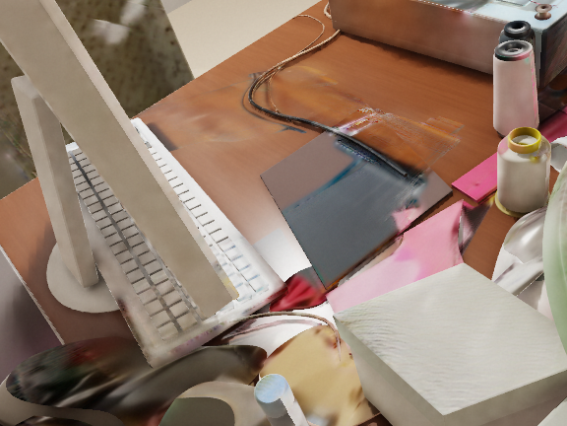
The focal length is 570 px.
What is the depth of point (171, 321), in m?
0.581
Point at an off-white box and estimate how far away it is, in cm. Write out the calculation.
Position in the image: (441, 340)
Edge pixels: (385, 379), (545, 316)
Span in pixels = √((545 − 385)² + (379 − 316)²) = 172 px
Actual span ≈ 11.3 cm
Depth = focal length × actual span / span in pixels = 570 × 11.3 / 172 = 37.4 cm
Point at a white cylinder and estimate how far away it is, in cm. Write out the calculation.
Position in the image: (271, 398)
Edge pixels: (263, 412), (294, 397)
Span in pixels = √((294 − 263)² + (412 − 397)²) = 34 px
Actual span ≈ 2.5 cm
Depth = focal length × actual span / span in pixels = 570 × 2.5 / 34 = 41.9 cm
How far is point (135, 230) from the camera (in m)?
0.689
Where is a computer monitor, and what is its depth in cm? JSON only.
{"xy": [64, 97], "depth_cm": 32.5}
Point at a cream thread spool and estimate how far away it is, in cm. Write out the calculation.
Position in the image: (524, 162)
Edge pixels: (497, 171), (550, 173)
Span in pixels = √((550 − 497)² + (173 − 171)²) = 53 px
Actual span ≈ 5.1 cm
Depth = focal length × actual span / span in pixels = 570 × 5.1 / 53 = 54.8 cm
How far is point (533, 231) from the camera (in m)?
0.542
